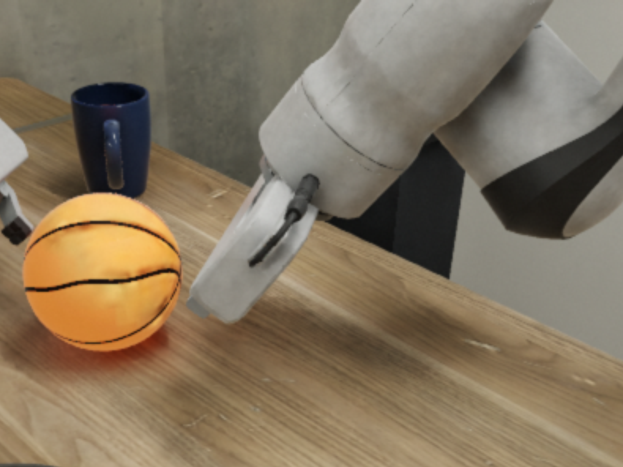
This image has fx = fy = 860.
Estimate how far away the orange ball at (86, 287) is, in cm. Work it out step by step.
True span ≈ 11.6 cm
Edges: (46, 328), (158, 216)
Apparent span = √((158 − 46)² + (328 − 216)²) = 158 px
Depth = focal length × true span / apparent span = 860 × 11.6 / 158 = 63.1 cm
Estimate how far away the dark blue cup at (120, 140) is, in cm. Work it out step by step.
True span ≈ 7.6 cm
Edges: (75, 140), (151, 140)
Apparent span = 151 − 75 = 76 px
Depth = focal length × true span / apparent span = 860 × 7.6 / 76 = 86.0 cm
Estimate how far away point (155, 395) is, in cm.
62.4
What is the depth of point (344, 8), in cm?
170.2
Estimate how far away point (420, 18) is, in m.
0.461
